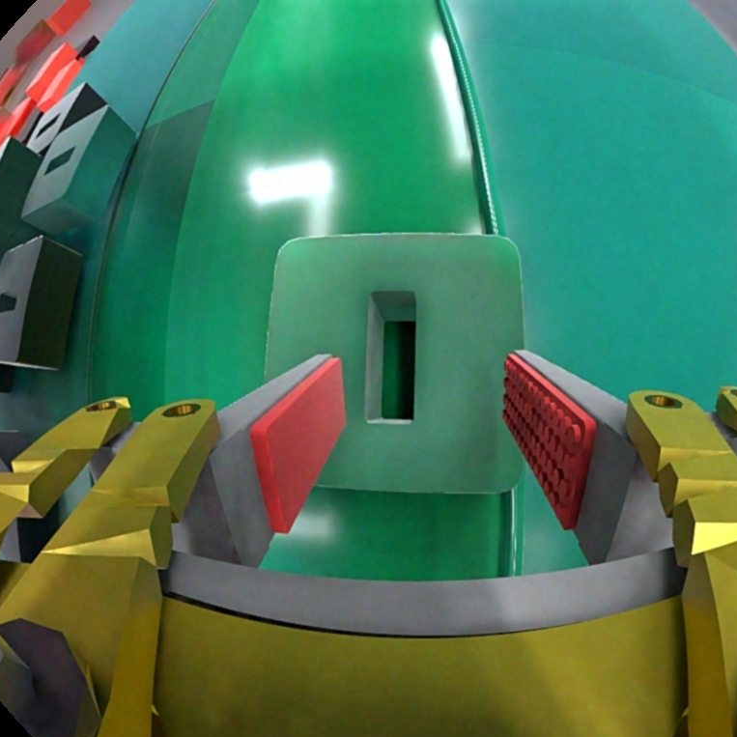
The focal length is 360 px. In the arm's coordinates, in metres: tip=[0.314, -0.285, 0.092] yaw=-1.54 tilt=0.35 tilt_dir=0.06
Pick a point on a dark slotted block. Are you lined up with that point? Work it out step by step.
Dark slotted block: pixel (30, 288)
Going straight down, the gripper lands at: (424, 393)
Offset right in the picture ≈ -0.296 m
Offset up in the picture ≈ 0.079 m
Picture right, in the arm's axes = (cos(yaw), sin(yaw)) = (cos(-1.54), sin(-1.54)) = (0.031, -1.000)
Picture up, in the arm's axes = (-sin(yaw), cos(yaw)) = (1.000, 0.031)
Move = offset right * picture right + offset up * picture up = -0.296 * (0.031, -1.000) + 0.079 * (1.000, 0.031) = (0.070, 0.298) m
Target = tip + move = (0.314, -0.285) + (0.070, 0.298) = (0.384, 0.013) m
Distance to move = sqrt(0.070^2 + 0.298^2) = 0.306 m
Lined up (within 0.02 m)? 0.306 >= 0.02, so no
